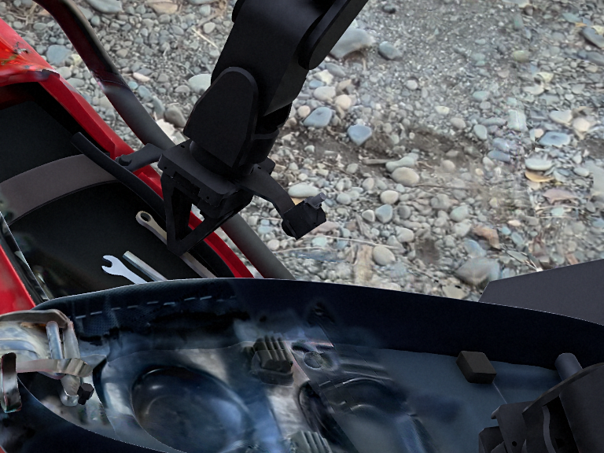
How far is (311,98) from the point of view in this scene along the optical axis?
2.416 m

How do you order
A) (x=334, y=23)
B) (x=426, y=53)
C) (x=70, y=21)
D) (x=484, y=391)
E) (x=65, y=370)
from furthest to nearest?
(x=426, y=53)
(x=70, y=21)
(x=484, y=391)
(x=334, y=23)
(x=65, y=370)

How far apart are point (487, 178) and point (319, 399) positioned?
1.129 metres

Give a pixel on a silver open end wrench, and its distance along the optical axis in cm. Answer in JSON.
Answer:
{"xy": [119, 267], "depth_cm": 143.0}

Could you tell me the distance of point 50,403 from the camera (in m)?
1.164

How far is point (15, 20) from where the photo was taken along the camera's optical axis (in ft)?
8.021

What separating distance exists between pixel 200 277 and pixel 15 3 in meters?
1.115

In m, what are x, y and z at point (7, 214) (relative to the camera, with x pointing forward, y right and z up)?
(1.369, -0.250, 0.010)

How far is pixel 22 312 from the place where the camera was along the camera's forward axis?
3.798ft

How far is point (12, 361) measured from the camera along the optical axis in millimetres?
1026

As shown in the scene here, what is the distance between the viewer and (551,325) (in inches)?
57.51

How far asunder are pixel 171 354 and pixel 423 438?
0.219m

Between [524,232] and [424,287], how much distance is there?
0.193m

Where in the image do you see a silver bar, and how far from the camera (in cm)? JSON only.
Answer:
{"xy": [150, 274], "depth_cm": 143.9}

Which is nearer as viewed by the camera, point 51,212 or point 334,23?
point 334,23

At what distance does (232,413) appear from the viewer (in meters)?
1.254

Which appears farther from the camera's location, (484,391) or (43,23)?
(43,23)

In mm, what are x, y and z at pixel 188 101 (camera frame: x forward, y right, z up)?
(2382, -168, 185)

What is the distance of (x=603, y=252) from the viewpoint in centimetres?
230.8
